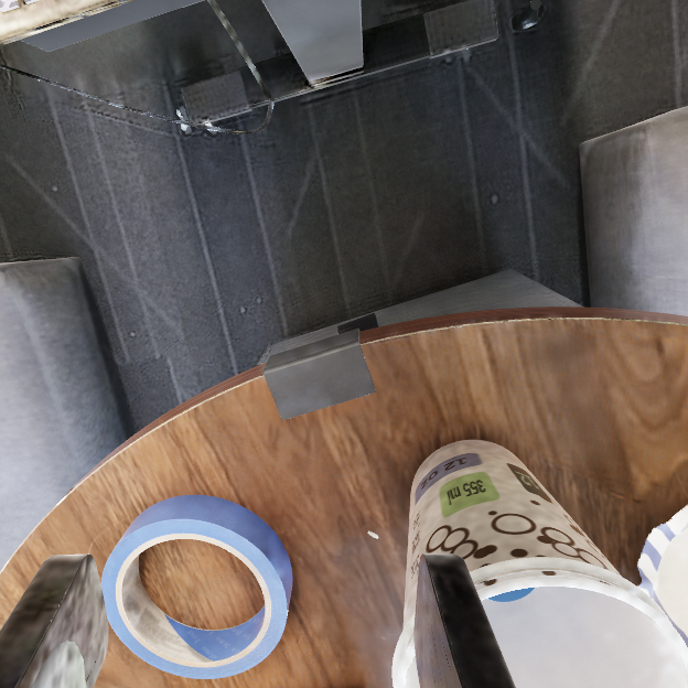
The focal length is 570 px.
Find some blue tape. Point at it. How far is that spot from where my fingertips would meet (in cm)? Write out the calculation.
Where the fingertips would meet: pixel (258, 579), depth ~ 9.9 cm
Blue tape: pixel (152, 632), depth ~ 30.9 cm
Ahead = object depth - fingertip depth = 30.9 - 9.9 = 21.0 cm
Right of the fingertips ~ -7.7 cm
Down from the fingertips ~ 11.3 cm
Total distance = sqrt(ahead**2 + right**2 + down**2) = sqrt(21.0**2 + (-7.7)**2 + 11.3**2) = 25.1 cm
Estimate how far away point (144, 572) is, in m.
0.32
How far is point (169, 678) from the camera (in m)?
0.34
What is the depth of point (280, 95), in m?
1.05
